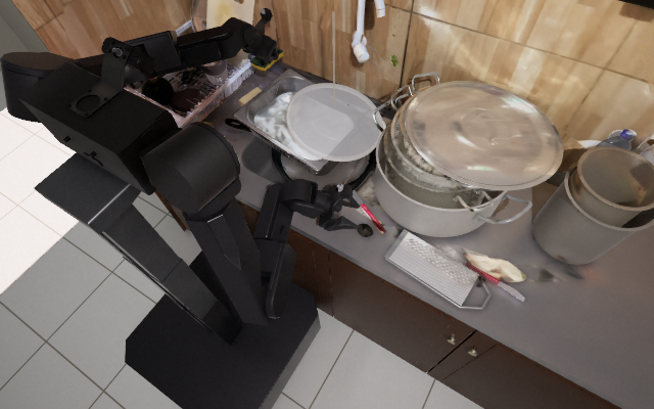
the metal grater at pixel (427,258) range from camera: 103.9 centimeters
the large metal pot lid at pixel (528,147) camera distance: 91.5 centimeters
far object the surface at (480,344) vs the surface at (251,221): The surface at (251,221)
